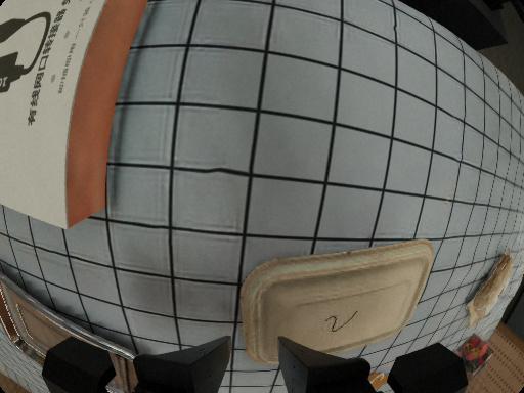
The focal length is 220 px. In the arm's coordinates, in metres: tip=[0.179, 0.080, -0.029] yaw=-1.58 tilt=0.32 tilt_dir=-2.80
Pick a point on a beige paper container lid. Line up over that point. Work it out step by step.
Beige paper container lid: pixel (397, 273)
Where the gripper would land: (252, 326)
Gap right in the image ≈ 0.120 m
Gap up in the image ≈ 0.034 m
Image right, in the arm's axes = (cos(yaw), sin(yaw)) = (cos(-1.58), sin(-1.58)) = (-0.009, -1.000)
Image up, in the arm's axes = (-sin(yaw), cos(yaw)) = (1.000, -0.009)
Move = gap right × image right + gap up × image up = 0.120 × (-0.009, -1.000) + 0.034 × (1.000, -0.009) = (0.033, -0.120) m
Goal = tip + move = (0.179, 0.080) + (0.033, -0.120) = (0.212, -0.040) m
Distance to move = √(0.033² + (-0.120)²) = 0.124 m
Already lined up (within 0.02 m)? 0.124 ≥ 0.02, so no
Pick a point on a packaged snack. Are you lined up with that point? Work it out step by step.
Packaged snack: pixel (481, 304)
Where the gripper would land: (252, 326)
Gap right in the image ≈ 0.329 m
Gap up in the image ≈ -0.064 m (measured in the arm's xy plane; from this camera angle, the point appears above the landing spot)
Image right, in the arm's axes = (cos(yaw), sin(yaw)) = (cos(-1.58), sin(-1.58)) = (-0.009, -1.000)
Image up, in the arm's axes = (-sin(yaw), cos(yaw)) = (1.000, -0.009)
Move = gap right × image right + gap up × image up = 0.329 × (-0.009, -1.000) + (-0.064) × (1.000, -0.009) = (-0.067, -0.328) m
Goal = tip + move = (0.179, 0.080) + (-0.067, -0.328) = (0.112, -0.248) m
Distance to move = √((-0.067)² + (-0.328)²) = 0.335 m
Lined up (within 0.02 m)? 0.335 ≥ 0.02, so no
